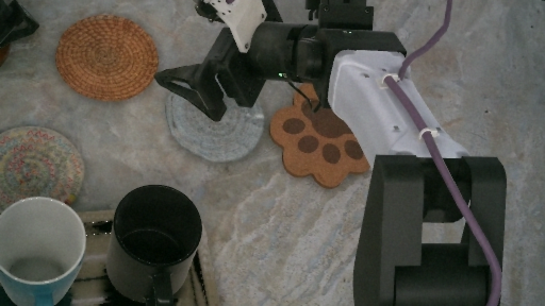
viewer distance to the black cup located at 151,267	37 inches.
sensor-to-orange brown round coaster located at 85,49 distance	45 inches.
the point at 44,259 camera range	40 inches.
